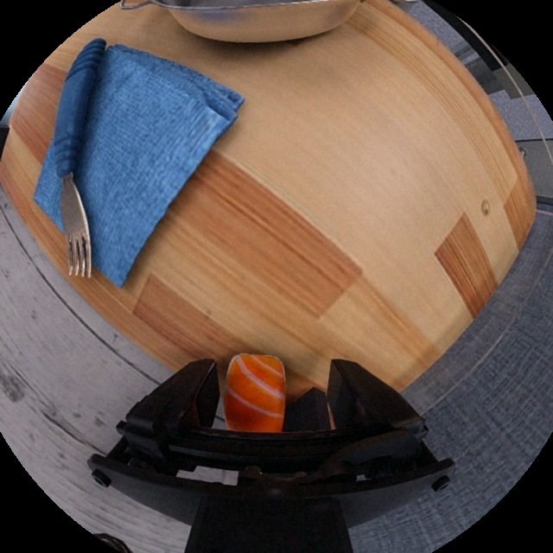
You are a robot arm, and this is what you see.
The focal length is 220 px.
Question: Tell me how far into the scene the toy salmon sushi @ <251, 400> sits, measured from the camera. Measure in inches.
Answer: About 3 inches.

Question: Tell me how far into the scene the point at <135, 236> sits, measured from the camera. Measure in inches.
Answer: About 3 inches.

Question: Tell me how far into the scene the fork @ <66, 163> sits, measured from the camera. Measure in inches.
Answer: About 2 inches.

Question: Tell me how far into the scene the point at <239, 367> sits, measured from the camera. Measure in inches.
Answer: About 4 inches.

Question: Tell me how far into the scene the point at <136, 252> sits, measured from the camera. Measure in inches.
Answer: About 3 inches.

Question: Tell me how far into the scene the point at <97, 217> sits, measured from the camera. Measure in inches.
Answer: About 3 inches.

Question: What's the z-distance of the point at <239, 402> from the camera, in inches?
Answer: About 3 inches.

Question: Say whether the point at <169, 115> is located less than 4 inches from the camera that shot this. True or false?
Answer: True.

